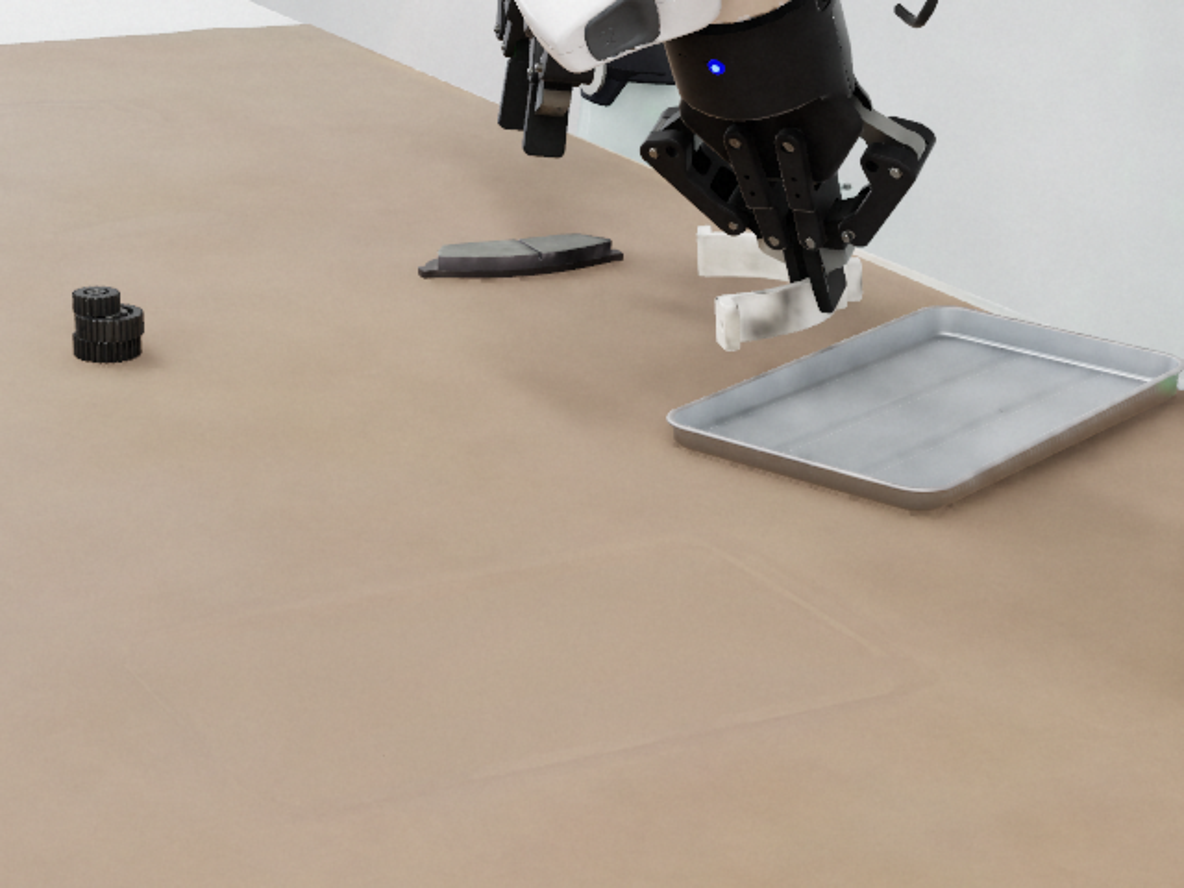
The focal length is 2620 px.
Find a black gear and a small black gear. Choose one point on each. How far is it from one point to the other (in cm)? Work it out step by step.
Black gear: at (124, 328), depth ≈ 124.0 cm
Small black gear: at (98, 298), depth ≈ 123.7 cm
Gap across the image ≈ 1.8 cm
Depth gap = 124.0 - 123.7 = 0.3 cm
Straight-line distance = √(gap across the image² + depth gap²) = √(1.8² + 0.3²) = 1.8 cm
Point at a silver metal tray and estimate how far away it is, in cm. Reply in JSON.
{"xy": [962, 422], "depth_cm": 118.2}
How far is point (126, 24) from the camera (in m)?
2.12
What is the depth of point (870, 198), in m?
1.10
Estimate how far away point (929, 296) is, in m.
1.40
